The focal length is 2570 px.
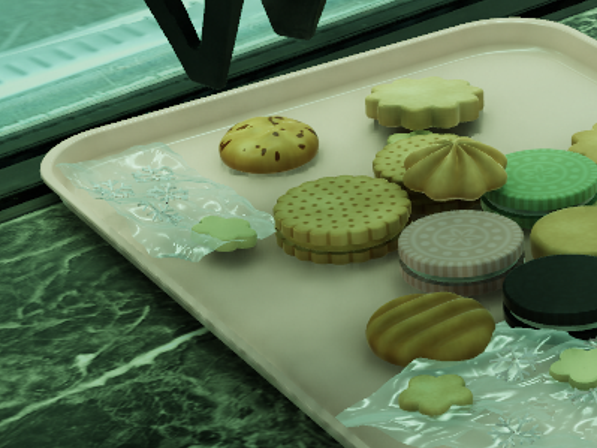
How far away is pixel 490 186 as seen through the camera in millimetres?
853

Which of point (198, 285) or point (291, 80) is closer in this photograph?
point (198, 285)

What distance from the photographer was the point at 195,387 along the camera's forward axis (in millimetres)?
784

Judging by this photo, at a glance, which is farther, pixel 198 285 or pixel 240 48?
pixel 240 48

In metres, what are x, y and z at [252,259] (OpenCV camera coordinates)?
(-0.015, 0.012, 0.850)

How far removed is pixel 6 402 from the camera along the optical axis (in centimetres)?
78.4

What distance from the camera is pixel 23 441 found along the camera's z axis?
2.503ft

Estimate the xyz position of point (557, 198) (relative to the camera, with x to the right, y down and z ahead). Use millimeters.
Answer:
(85, -8, 849)

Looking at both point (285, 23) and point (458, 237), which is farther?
point (285, 23)

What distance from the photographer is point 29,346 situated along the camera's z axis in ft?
2.67

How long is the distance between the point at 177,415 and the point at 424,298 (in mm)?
87

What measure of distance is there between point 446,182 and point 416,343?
0.09 metres

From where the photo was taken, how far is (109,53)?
1.02m

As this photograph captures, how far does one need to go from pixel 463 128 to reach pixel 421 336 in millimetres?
171

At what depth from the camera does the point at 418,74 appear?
3.208ft

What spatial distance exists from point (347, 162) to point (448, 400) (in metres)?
0.18

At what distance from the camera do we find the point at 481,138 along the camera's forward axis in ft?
3.02
